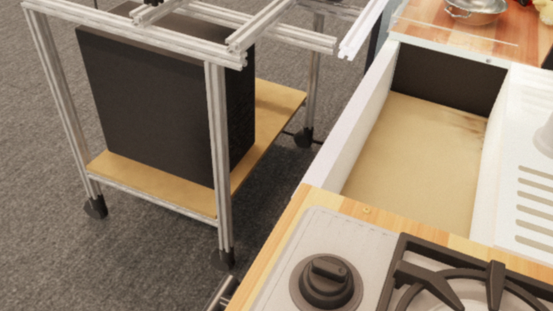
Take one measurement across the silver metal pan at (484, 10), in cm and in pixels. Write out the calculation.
True size ~ 9.0 cm
Edges: (444, 6), (507, 4)
Size in the image = sqrt((507 - 444)**2 + (6 - 4)**2) = 63 px
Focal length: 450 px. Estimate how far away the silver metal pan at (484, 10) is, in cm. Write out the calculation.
Distance from the camera = focal length * true size / size in the image = 450 * 9.0 / 63 = 64.3 cm
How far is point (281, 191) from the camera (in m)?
1.074
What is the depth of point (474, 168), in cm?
55.7
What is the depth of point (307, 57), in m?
1.572
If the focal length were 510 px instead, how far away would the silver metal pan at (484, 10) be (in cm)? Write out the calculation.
Distance from the camera = focal length * true size / size in the image = 510 * 9.0 / 63 = 72.9 cm
